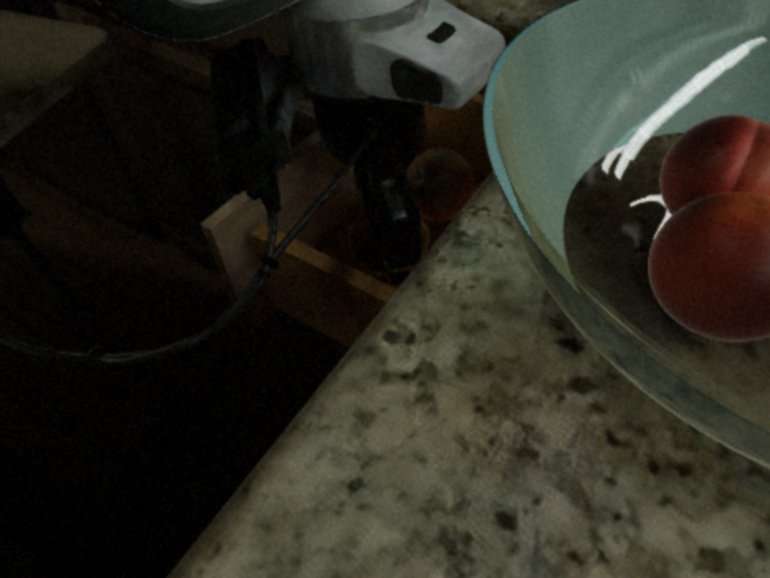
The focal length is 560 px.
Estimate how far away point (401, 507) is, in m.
0.218
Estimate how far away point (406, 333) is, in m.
0.271
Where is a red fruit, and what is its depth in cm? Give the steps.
Pixel: (710, 290)
Endpoints: (735, 191), (735, 342)
Span in the image = 342 - 191 = 151 px
Real span ~ 6.4 cm
Distance = focal length * real span / span in the image = 560 * 6.4 / 151 = 23.7 cm
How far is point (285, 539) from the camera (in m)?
0.209
